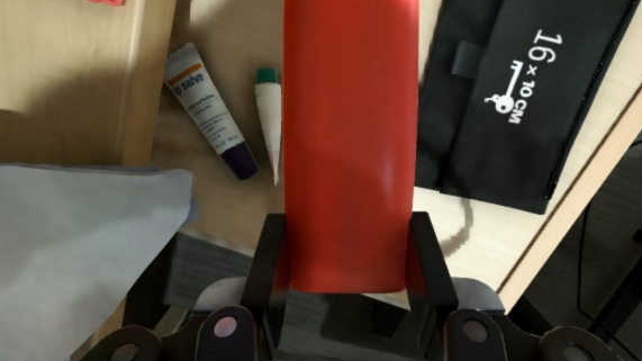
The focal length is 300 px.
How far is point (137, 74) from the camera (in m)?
0.122
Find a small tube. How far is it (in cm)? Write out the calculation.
Position in the image: (186, 79)
Edges: (174, 52), (225, 150)
Size in pixels = √((225 − 174)² + (150 − 52)²) = 110 px
Actual size ≈ 6.3 cm
Depth = focal length × actual size ÷ size in pixels = 300 × 6.3 ÷ 110 = 17.2 cm
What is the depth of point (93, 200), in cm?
10.7
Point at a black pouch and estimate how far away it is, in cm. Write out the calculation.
Position in the image: (544, 61)
Edges: (441, 17), (606, 69)
Size in pixels = √((606 − 441)² + (69 − 17)²) = 173 px
Actual size ≈ 10.1 cm
Depth = focal length × actual size ÷ size in pixels = 300 × 10.1 ÷ 173 = 17.5 cm
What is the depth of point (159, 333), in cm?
94.7
